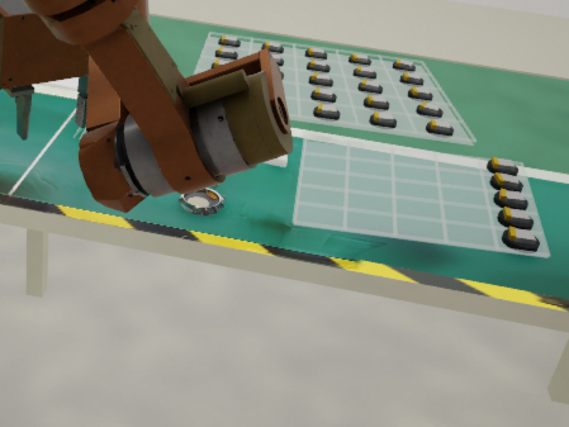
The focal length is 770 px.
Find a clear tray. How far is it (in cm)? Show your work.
Pixel: (416, 198)
Edge pixels: (298, 178), (537, 209)
Apparent span = sqrt((537 - 298)**2 + (209 - 178)**2) = 241 px
True span ~ 29.7 cm
Depth = focal length * true span / apparent span = 770 * 29.7 / 241 = 94.9 cm
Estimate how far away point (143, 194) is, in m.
0.550
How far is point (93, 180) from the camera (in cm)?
54.2
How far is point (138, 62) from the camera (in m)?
0.473
